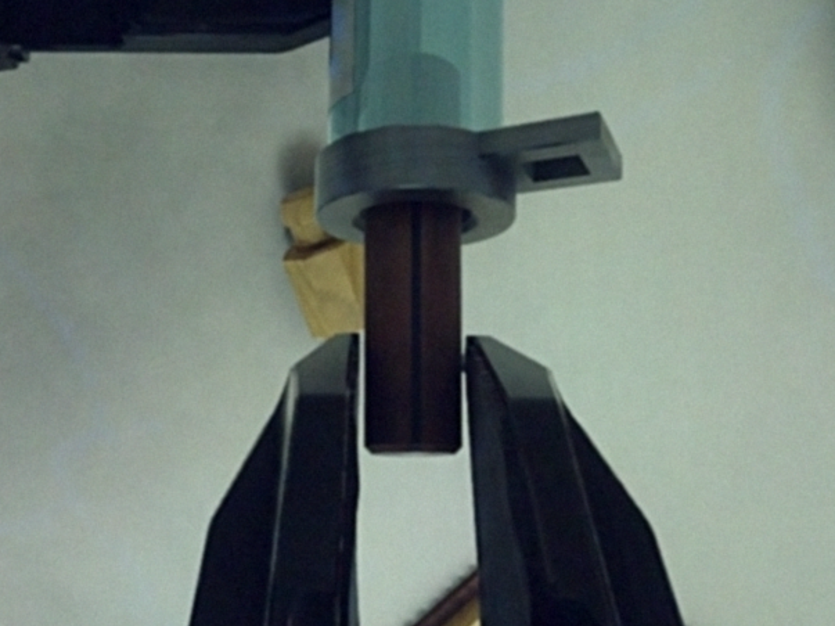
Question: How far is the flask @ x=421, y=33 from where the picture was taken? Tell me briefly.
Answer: I'd estimate 11.3 cm.

